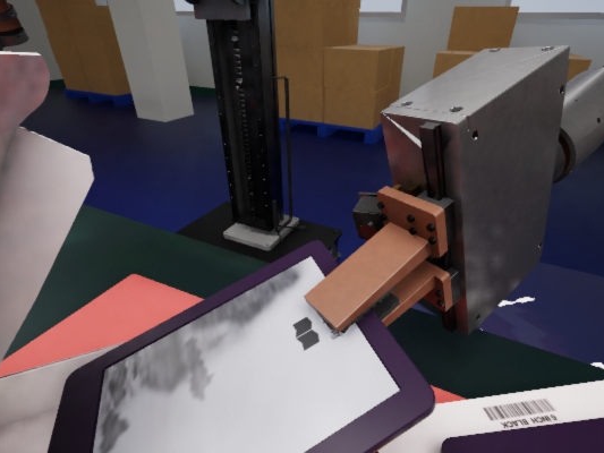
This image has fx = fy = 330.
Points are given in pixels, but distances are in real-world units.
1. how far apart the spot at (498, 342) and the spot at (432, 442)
5.0 in.
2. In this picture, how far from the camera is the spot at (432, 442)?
6.1 in.
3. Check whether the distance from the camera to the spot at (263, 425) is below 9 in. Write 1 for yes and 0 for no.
1
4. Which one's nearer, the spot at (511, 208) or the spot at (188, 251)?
The spot at (511, 208).
